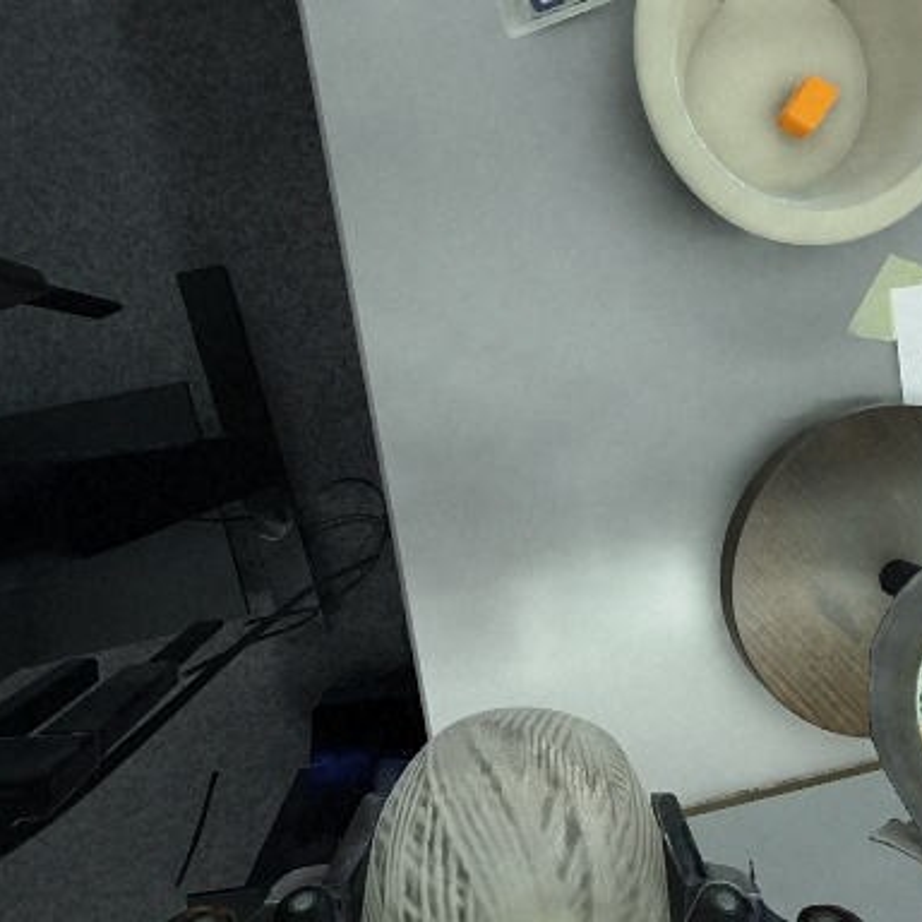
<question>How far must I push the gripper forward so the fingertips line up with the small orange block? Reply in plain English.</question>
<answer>The small orange block is 88 mm ahead.</answer>
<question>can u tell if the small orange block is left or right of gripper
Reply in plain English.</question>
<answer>That's right.</answer>
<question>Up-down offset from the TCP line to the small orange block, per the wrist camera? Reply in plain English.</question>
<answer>Estimate: 257 mm up.</answer>
